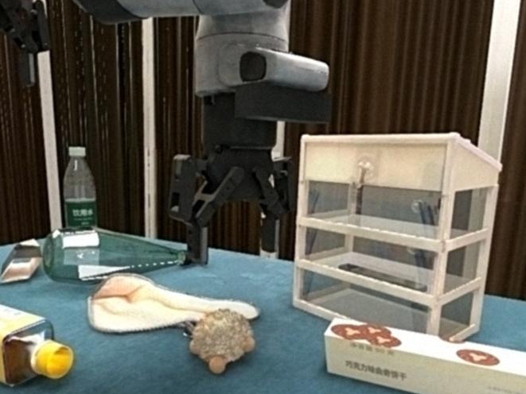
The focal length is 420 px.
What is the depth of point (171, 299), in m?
0.622
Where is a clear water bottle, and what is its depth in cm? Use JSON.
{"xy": [83, 202], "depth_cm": 85.8}
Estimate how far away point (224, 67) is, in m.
0.359
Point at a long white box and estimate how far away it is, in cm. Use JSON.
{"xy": [395, 352], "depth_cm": 40.5}
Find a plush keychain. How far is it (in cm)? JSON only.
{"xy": [220, 345], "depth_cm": 43.7}
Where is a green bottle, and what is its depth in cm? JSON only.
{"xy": [68, 255], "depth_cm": 64.3}
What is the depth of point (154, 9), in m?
0.314
